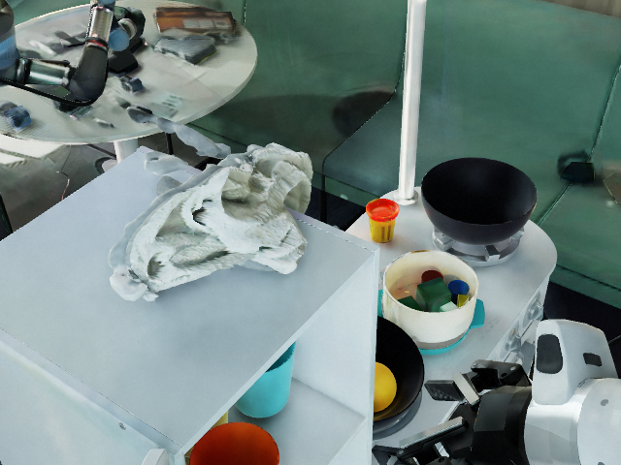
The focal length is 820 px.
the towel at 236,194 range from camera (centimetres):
67.1
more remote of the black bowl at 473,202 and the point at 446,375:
black bowl at 473,202
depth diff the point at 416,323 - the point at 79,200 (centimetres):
29.7
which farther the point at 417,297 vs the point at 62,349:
point at 417,297
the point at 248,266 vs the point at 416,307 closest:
point at 248,266
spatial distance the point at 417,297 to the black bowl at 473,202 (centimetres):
26.0
